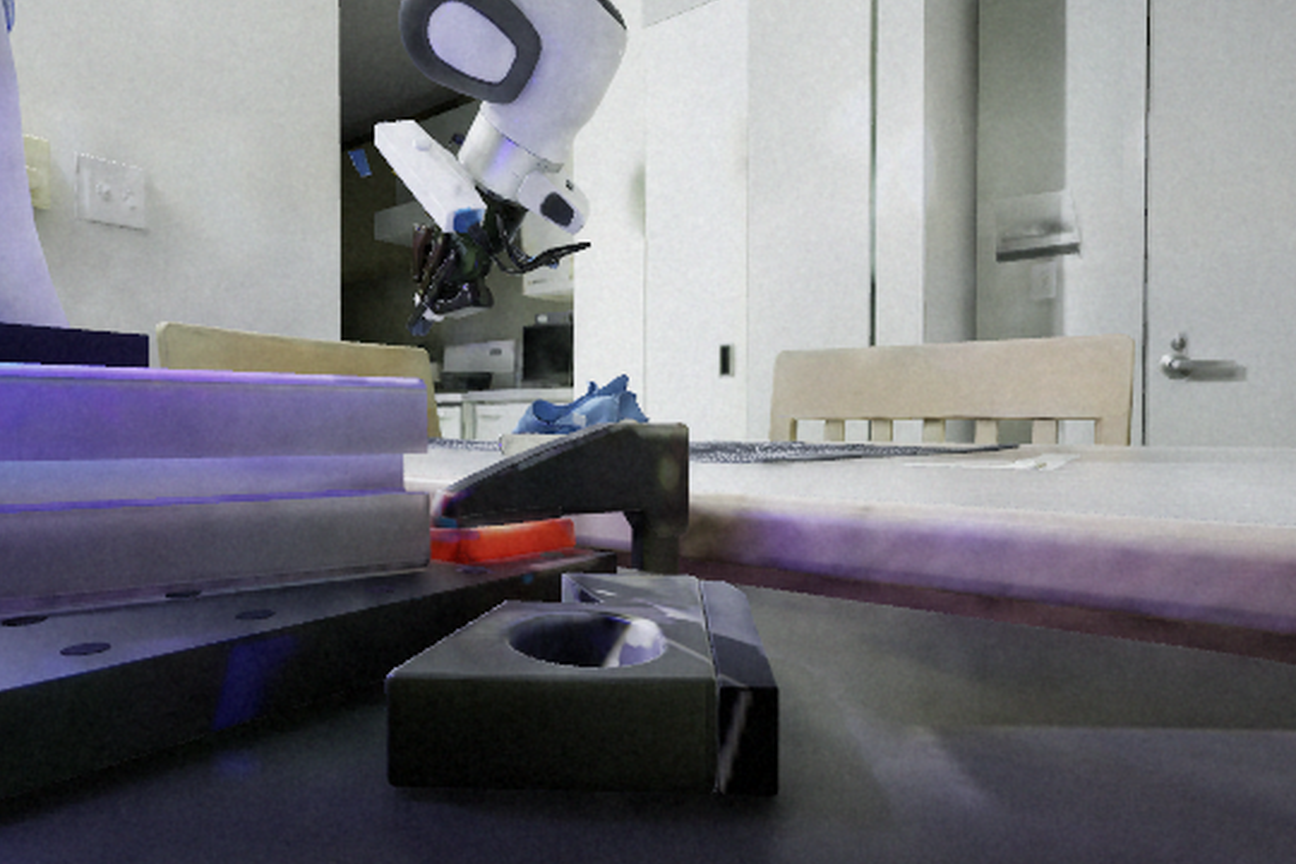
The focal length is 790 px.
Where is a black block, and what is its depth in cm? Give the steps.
Location: (574, 716)
Endpoints: (386, 678), (777, 687)
Size in pixels = sqrt((777 - 386)^2 + (687 - 678)^2) = 391 px
Real size ≈ 4.6 cm
Depth = focal length * real size / size in pixels = 790 * 4.6 / 391 = 9.3 cm
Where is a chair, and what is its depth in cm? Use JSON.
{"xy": [1074, 387], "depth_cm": 91.1}
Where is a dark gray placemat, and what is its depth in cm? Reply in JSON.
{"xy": [730, 450], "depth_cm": 56.3}
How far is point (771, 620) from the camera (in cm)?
17.7
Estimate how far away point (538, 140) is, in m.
0.668
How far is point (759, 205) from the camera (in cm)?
234.0
